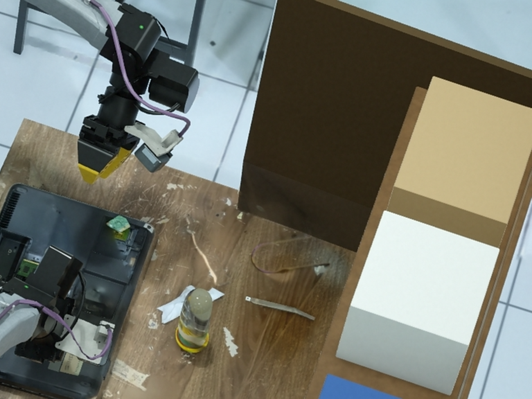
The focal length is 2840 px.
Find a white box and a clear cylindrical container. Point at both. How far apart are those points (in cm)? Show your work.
White box: pixel (413, 281), depth: about 367.7 cm
Clear cylindrical container: pixel (192, 346), depth: about 432.9 cm
Difference across the image: about 30.5 cm
Depth difference = 432.9 - 367.7 = 65.2 cm
Distance = sqrt(difference across the image^2 + depth difference^2) = sqrt(30.5^2 + 65.2^2) = 72.0 cm
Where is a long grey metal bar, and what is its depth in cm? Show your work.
Location: (291, 309)
Edges: (245, 298), (313, 317)
Apparent size = sqrt((313 - 245)^2 + (317 - 298)^2) = 71 px
True size: about 10.9 cm
Depth = focal length * true size / apparent size = 2840 * 10.9 / 71 = 436.0 cm
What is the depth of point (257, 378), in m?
4.325
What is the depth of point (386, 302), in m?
3.655
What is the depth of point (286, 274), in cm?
443.6
